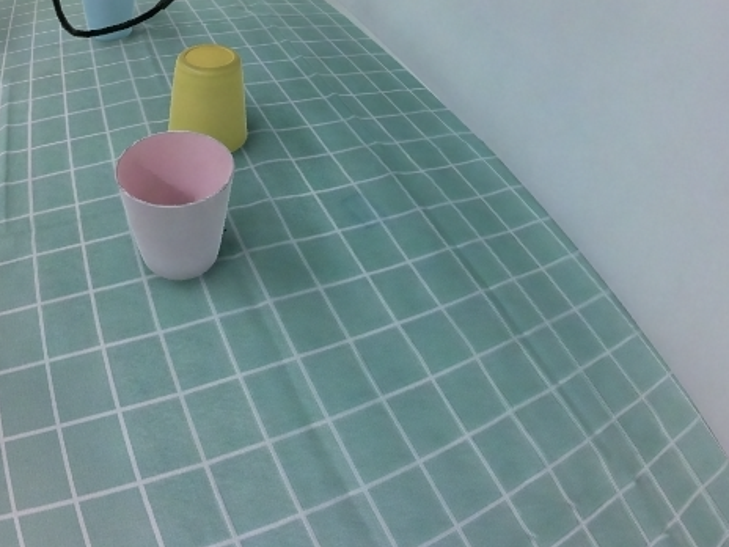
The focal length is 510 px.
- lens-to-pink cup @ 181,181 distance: 34 cm
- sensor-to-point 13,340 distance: 27 cm
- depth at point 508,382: 34 cm
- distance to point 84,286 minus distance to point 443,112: -25 cm
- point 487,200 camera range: 47 cm
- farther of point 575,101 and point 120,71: Point 120,71
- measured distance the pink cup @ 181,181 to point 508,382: 27 cm
